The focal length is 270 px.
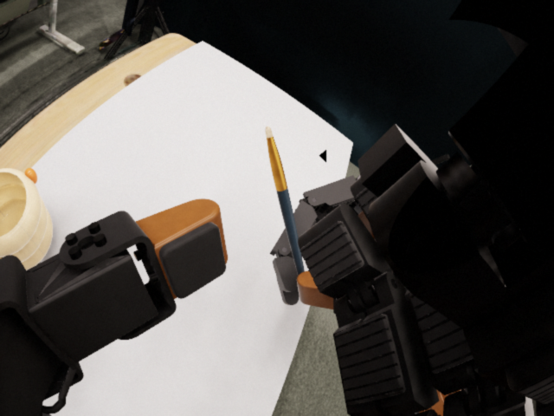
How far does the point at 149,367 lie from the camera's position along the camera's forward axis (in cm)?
27.2

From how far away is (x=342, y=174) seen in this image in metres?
0.630

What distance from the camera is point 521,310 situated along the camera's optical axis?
0.55 inches

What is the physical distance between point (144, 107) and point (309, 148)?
36.9 cm

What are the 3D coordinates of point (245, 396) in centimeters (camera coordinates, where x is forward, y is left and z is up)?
(31.0, 4.4, -26.0)

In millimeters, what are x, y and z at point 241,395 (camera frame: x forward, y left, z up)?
(309, 49, -257)

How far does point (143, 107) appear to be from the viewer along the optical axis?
0.436 m

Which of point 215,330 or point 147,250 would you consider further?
point 215,330

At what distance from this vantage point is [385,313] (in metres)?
0.076

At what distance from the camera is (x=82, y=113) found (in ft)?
1.266

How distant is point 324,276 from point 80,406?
348mm

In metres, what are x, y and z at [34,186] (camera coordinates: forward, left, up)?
(0.214, 0.268, 0.023)

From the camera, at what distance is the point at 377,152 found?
0.023 metres

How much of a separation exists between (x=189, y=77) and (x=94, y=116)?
0.233 metres

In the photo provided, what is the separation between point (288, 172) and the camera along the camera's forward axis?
1.780ft

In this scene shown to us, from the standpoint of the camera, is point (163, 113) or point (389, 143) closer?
point (389, 143)

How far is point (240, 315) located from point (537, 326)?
38.8cm

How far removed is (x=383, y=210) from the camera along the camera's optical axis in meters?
0.018

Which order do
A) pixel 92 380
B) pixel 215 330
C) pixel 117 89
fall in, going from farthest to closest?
pixel 117 89 → pixel 215 330 → pixel 92 380

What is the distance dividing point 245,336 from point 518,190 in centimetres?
39.2

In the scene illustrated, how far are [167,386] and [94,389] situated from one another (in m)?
0.095

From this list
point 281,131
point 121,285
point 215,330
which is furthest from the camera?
point 281,131

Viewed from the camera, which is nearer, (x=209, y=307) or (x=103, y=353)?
(x=103, y=353)
